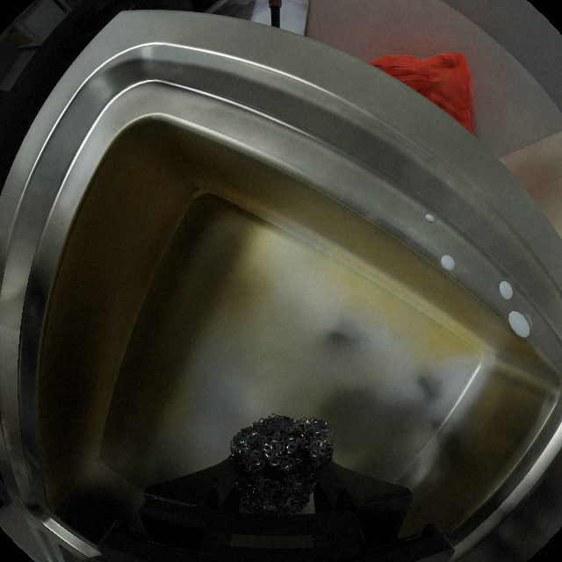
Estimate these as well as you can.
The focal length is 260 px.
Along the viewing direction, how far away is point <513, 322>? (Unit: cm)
Point <513, 322> sits about 11.5 cm away.
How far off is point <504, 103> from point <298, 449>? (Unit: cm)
Around 76.2 cm, point to point.
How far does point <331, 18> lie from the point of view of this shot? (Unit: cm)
The depth is 36.9 cm.
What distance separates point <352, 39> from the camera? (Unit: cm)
41.5 cm or so.
